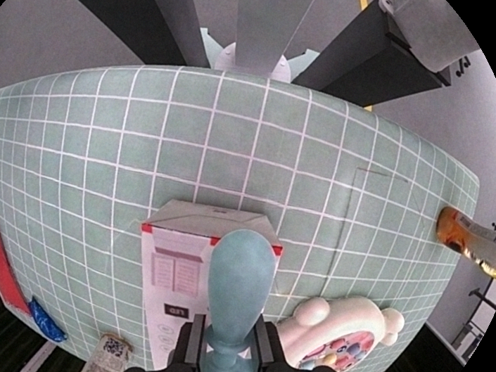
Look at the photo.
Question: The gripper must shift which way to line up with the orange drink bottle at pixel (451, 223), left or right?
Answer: I'm going with right.

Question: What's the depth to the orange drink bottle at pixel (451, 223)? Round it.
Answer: It's about 18 centimeters away.

